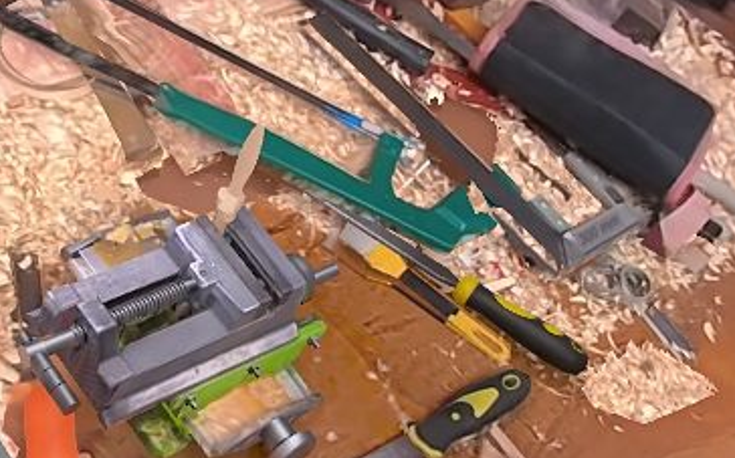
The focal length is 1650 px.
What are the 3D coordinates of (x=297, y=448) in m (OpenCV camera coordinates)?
(-0.044, 0.139, 1.040)

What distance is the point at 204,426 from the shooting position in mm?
1047

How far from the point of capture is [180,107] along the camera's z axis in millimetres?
1216

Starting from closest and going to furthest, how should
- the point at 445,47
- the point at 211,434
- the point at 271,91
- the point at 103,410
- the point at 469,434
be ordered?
the point at 103,410 < the point at 211,434 < the point at 469,434 < the point at 271,91 < the point at 445,47

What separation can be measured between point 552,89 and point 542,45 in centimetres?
4.1

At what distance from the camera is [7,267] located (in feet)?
3.599

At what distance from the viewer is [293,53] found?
1318 mm

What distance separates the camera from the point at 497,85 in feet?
4.452

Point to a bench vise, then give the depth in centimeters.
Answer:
[217, 303], 102.2 centimeters

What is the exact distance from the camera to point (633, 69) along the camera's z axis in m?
1.393

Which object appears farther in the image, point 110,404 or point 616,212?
point 616,212

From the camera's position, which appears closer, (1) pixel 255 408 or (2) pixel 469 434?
(1) pixel 255 408

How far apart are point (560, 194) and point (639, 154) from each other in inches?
2.81

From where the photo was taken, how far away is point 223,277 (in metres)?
1.020

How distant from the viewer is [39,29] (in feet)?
3.933

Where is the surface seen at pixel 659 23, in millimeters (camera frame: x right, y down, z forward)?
(266, -188, 1503)

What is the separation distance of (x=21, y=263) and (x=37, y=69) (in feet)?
0.553

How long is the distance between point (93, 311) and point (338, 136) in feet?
1.212
